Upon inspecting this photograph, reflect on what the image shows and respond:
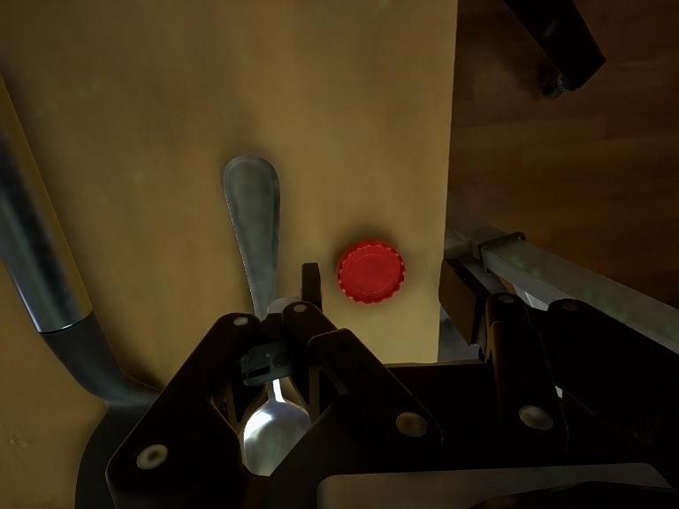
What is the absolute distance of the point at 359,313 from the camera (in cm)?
19.1

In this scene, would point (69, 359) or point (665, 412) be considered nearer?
point (665, 412)

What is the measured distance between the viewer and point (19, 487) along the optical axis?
219 millimetres

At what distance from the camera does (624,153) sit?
3.135 ft

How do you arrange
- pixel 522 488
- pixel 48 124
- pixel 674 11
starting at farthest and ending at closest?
pixel 674 11
pixel 48 124
pixel 522 488

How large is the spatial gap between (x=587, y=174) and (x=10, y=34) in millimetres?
1137

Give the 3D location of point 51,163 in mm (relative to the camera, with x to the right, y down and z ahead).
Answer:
(-114, -36, 149)

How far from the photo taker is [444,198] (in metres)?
0.170

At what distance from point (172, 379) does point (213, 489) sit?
0.096 ft

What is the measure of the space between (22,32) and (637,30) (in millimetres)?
1135

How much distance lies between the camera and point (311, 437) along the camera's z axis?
3.08 inches

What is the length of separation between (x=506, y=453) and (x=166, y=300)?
0.513ft

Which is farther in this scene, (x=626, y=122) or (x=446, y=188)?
(x=626, y=122)

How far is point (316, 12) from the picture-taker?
0.447 ft

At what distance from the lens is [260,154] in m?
0.155

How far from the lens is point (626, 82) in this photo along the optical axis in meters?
0.884

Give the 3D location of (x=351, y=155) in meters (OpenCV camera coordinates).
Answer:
(0.005, -0.042, 0.158)
